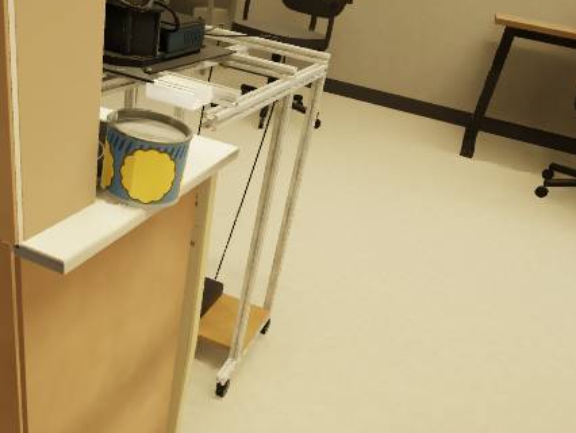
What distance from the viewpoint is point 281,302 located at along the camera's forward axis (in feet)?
5.080

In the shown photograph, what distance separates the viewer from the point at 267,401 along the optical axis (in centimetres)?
118.7

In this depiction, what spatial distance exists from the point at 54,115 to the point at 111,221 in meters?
0.085

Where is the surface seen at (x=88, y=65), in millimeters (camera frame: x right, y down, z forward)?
(-126, -94, 340)

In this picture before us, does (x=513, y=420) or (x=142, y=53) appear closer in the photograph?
(x=142, y=53)

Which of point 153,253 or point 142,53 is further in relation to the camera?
point 142,53

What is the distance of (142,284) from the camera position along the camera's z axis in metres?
0.523

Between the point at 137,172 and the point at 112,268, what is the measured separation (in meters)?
0.111

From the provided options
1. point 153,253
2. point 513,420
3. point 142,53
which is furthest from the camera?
point 513,420

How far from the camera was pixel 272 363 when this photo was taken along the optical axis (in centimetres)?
130.5

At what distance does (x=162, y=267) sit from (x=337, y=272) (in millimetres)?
1249

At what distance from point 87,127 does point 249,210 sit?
1.698 metres

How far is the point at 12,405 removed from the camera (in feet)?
1.259

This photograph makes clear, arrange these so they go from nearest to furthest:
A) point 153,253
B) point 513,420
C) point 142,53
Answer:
point 153,253, point 142,53, point 513,420

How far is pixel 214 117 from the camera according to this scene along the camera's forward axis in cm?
67.4

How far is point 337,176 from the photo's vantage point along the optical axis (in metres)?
2.571

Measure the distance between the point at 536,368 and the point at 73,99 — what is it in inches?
59.14

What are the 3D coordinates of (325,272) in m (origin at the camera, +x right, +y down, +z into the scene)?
(0.112, 0.180, 1.751)

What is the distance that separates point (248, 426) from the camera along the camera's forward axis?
3.637 feet

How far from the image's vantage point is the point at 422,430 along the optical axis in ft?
3.972

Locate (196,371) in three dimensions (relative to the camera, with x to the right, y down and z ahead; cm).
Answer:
(-21.1, 35.5, 122.2)
